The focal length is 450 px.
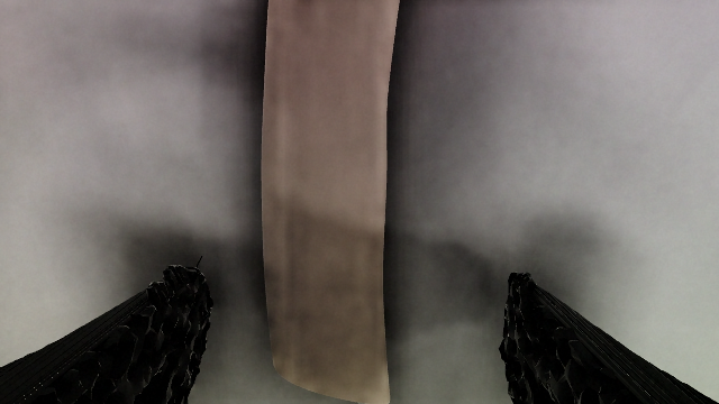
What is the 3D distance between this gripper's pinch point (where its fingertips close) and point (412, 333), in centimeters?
2.0

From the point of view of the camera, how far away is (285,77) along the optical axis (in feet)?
0.24

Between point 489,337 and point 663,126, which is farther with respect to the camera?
point 489,337

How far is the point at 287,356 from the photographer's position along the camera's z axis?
97 mm

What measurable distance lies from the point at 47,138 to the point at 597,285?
12.1 centimetres

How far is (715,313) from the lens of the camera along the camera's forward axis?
0.10 metres

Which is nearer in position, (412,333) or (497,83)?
(497,83)

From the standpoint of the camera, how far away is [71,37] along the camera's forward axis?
3.27 inches

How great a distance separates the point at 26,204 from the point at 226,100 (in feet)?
0.17

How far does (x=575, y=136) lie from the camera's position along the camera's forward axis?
0.09 meters

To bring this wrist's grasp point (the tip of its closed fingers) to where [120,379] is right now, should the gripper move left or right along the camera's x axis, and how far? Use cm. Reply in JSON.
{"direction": "left", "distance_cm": 3.4}

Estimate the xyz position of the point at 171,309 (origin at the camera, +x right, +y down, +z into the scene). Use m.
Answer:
(-0.034, 0.020, 0.083)

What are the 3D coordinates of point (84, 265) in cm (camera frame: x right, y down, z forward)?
(-6.3, 1.4, 10.4)

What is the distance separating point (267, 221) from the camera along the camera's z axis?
0.09m

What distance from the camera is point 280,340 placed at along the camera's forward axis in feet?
0.32

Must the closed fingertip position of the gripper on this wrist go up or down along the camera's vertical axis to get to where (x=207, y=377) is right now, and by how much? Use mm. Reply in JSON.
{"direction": "down", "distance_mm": 25}

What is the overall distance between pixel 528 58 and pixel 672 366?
86mm

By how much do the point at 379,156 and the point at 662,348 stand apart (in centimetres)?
8.6

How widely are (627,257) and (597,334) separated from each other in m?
0.04

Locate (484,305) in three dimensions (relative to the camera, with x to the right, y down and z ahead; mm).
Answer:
(29, 24, 105)

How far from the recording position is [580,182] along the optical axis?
0.302ft

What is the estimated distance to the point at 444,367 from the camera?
11.4 centimetres

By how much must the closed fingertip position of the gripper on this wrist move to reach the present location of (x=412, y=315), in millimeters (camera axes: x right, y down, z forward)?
(14, 7, 6)

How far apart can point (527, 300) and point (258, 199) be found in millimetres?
57
